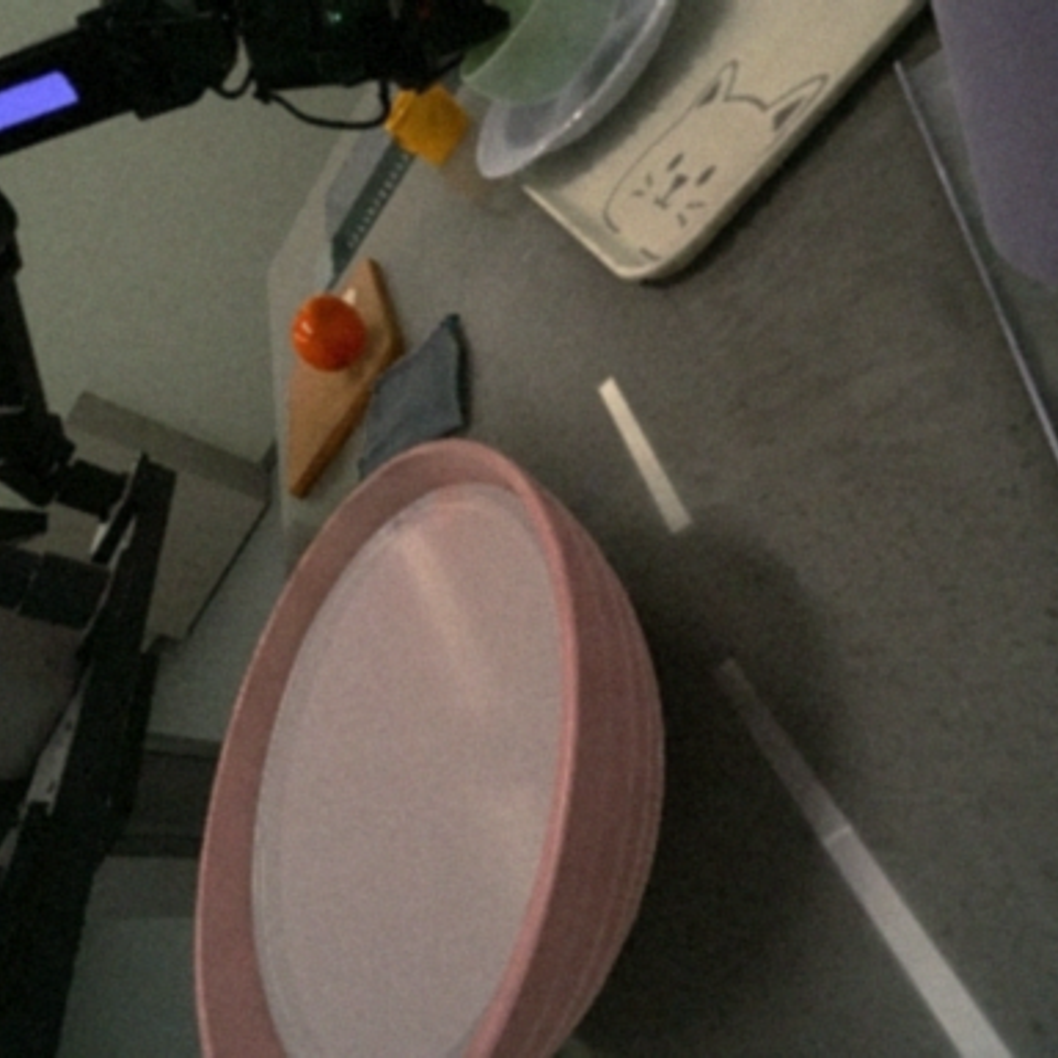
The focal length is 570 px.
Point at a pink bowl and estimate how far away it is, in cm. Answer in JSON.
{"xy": [599, 637], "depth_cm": 14.5}
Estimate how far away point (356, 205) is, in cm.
103.8
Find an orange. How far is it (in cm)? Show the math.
Pixel: (343, 340)
Edges: (329, 295), (329, 371)
Apparent size = 371 - 295 = 76 px
Real size ~ 7.3 cm
Depth = focal length * real size / apparent size = 570 * 7.3 / 76 = 54.8 cm
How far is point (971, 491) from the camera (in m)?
0.167
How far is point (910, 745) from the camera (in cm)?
15.6
